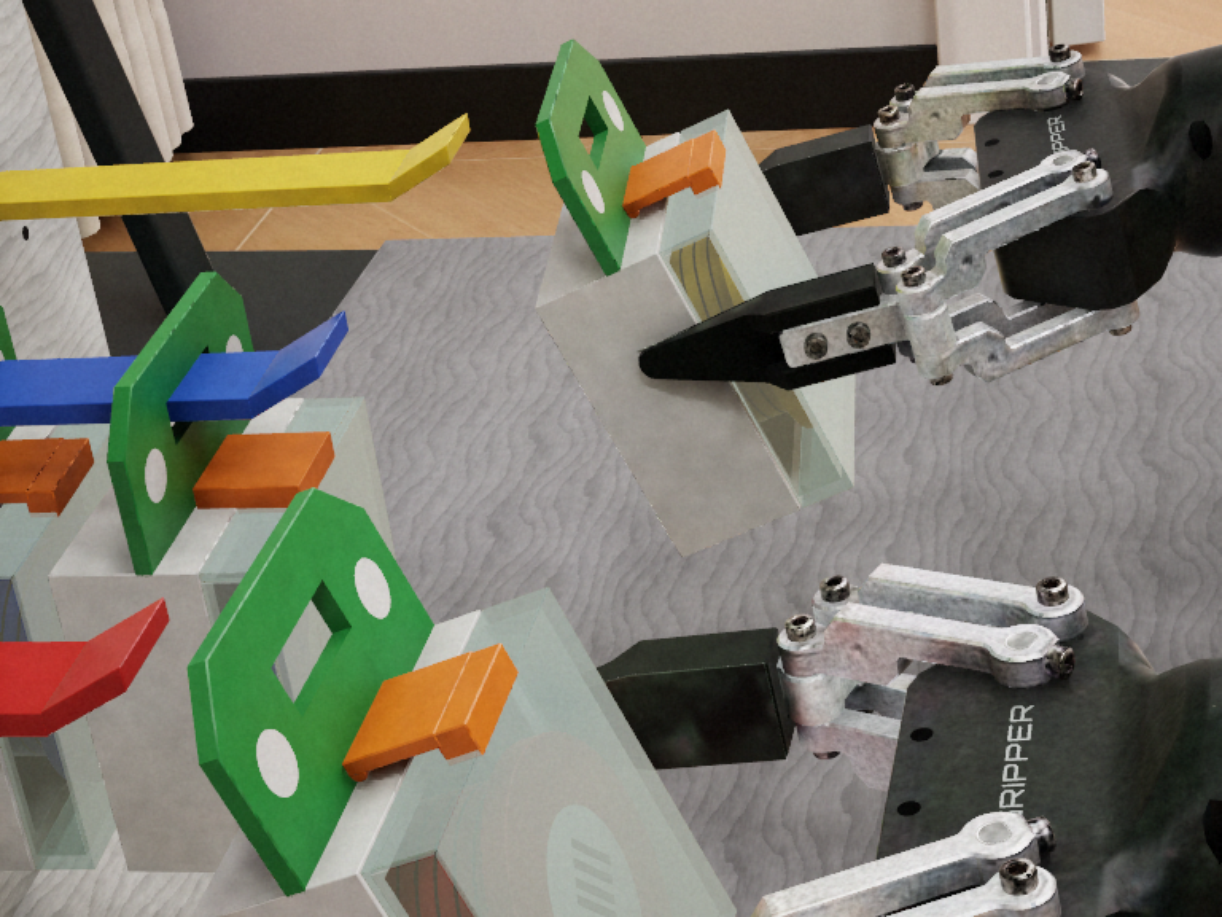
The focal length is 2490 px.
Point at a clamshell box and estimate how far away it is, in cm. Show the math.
Location: (739, 457)
Opposite edges: (555, 65), (793, 512)
Apparent size = √((793 - 555)² + (512 - 65)²) = 506 px
Physical size ≈ 12.2 cm
Depth = focal length × physical size / apparent size = 2490 × 12.2 / 506 = 60.0 cm
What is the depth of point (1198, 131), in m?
0.572
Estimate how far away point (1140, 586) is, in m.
0.746
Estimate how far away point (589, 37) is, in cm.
184.8
